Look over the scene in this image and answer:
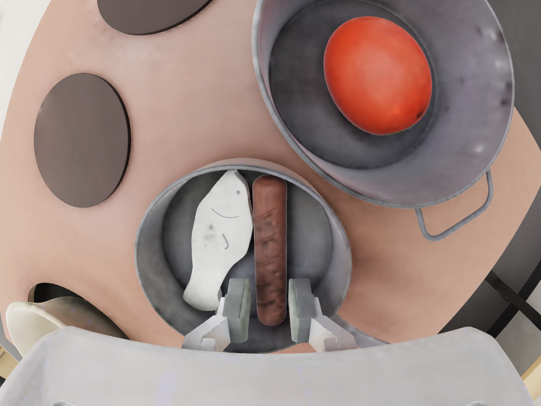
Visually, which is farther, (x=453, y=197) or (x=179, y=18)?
(x=179, y=18)

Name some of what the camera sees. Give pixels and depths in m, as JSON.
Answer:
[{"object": "brown sausage", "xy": [274, 240], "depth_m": 0.145}, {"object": "red tomato", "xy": [356, 70], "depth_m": 0.097}, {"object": "white fish", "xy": [214, 241], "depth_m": 0.151}]

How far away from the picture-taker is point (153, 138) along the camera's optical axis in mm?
153

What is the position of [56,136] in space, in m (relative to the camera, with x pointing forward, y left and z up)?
(0.146, 0.159, 0.050)

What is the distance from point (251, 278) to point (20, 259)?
0.252 meters

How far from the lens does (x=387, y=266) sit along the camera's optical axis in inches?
7.02

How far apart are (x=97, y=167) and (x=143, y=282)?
86 mm

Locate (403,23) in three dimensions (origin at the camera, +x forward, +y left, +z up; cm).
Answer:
(12.4, -8.3, 11.2)

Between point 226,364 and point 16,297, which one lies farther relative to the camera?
point 16,297

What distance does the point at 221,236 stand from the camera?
0.150 metres

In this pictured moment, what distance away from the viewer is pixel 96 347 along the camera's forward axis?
77 millimetres

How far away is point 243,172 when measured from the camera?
15.3 cm

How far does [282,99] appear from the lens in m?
0.140

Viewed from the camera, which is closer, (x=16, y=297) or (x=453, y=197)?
(x=453, y=197)

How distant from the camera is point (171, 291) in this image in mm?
161

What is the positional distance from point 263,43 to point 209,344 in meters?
0.126

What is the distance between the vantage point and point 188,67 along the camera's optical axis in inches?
5.53

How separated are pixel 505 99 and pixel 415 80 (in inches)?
1.94
